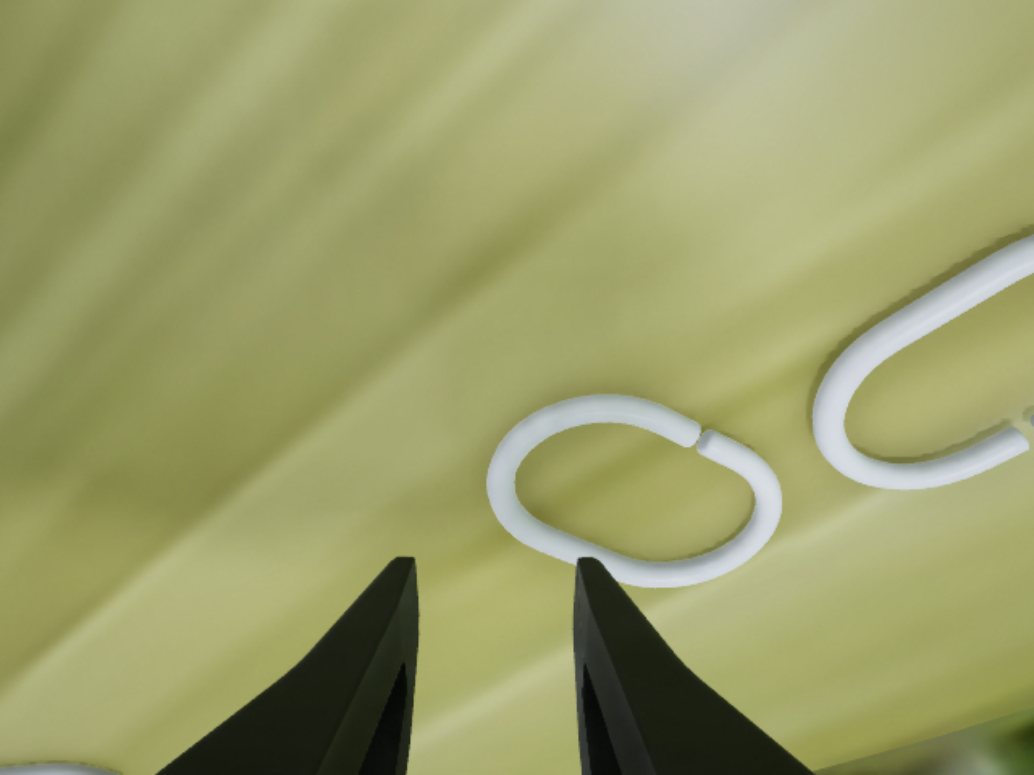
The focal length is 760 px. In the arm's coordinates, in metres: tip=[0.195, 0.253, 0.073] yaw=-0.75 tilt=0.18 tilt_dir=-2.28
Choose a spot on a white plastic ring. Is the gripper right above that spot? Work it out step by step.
White plastic ring: pixel (504, 467)
Spot straight below the gripper: (497, 487)
Offset right in the picture: about 0.002 m
Offset up in the picture: about 0.004 m
Picture right, in the arm's axes = (cos(yaw), sin(yaw)) = (cos(-0.75), sin(-0.75)) = (0.732, -0.682)
Picture up, in the arm's axes = (-sin(yaw), cos(yaw)) = (0.682, 0.732)
Move = offset right * picture right + offset up * picture up = 0.002 * (0.732, -0.682) + 0.004 * (0.682, 0.732) = (0.004, 0.002) m
Target = tip + move = (0.195, 0.253) + (0.004, 0.002) = (0.199, 0.255) m
Distance to move = sqrt(0.004^2 + 0.002^2) = 0.004 m
Lined up (within 0.02 m)? 0.004 < 0.02, so yes
